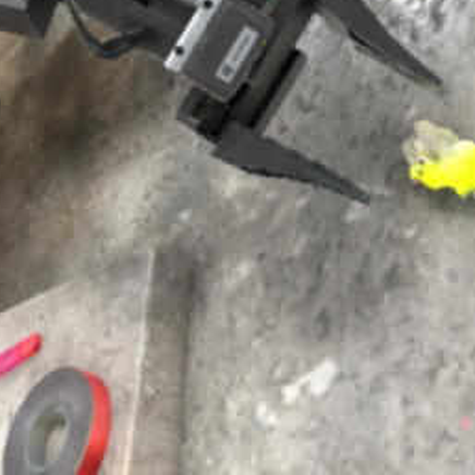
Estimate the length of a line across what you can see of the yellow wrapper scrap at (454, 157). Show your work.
Real span ~ 2.6 cm
Opposite edges: (442, 186), (462, 140)
Apparent span = sqrt((462 - 442)**2 + (186 - 140)**2) = 50 px
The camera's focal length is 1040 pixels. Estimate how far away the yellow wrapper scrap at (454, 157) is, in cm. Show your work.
Depth = focal length * real span / apparent span = 1040 * 2.6 / 50 = 54.1 cm
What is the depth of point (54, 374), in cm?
65.1
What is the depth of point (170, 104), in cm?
79.5
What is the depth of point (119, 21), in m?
0.55
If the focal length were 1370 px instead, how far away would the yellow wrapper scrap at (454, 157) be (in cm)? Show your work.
Depth = focal length * real span / apparent span = 1370 * 2.6 / 50 = 71.2 cm
